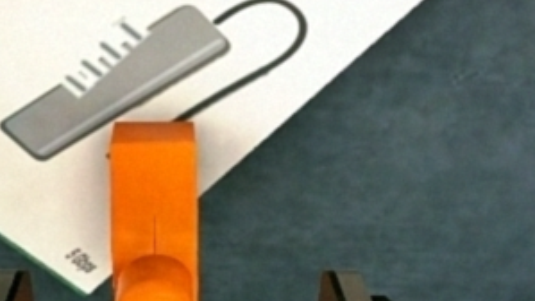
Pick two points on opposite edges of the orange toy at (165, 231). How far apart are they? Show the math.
Actual span: about 3.1 cm
Edge pixels: (111, 233), (198, 231)
Span in pixels = sqrt((198 - 111)^2 + (233 - 231)^2) = 87 px
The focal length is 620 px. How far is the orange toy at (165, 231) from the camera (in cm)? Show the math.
Distance = focal length * actual span / span in pixels = 620 * 3.1 / 87 = 22.1 cm
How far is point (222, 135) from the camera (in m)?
0.243
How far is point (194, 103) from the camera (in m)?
0.237
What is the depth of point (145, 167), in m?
0.223
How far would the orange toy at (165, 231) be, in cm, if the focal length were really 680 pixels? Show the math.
Distance = focal length * actual span / span in pixels = 680 * 3.1 / 87 = 24.2 cm
